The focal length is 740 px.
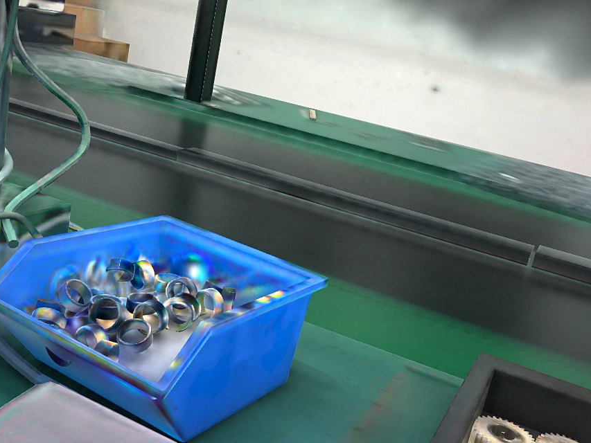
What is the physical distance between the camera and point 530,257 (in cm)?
88.1

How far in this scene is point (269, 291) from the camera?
0.43 metres

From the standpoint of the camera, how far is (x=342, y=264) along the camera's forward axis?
0.72 meters

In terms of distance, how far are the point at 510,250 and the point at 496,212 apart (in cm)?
27.2

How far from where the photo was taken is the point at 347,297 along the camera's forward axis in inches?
25.01

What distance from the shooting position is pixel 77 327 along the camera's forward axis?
394 mm

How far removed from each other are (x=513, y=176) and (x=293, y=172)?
1.654 ft

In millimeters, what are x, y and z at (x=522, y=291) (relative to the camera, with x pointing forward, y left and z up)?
(751, -229, -71)

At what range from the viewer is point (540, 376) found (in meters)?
0.43

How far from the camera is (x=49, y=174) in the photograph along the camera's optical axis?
512mm

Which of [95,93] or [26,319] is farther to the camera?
[95,93]

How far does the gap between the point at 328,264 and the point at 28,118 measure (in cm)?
61.7

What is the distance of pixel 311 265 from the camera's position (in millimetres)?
699

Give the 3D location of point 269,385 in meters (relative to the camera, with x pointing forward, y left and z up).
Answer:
(0.414, 0.015, -0.092)

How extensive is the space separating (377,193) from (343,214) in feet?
0.58

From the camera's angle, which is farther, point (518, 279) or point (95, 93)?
point (95, 93)

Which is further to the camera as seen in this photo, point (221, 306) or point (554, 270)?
point (554, 270)
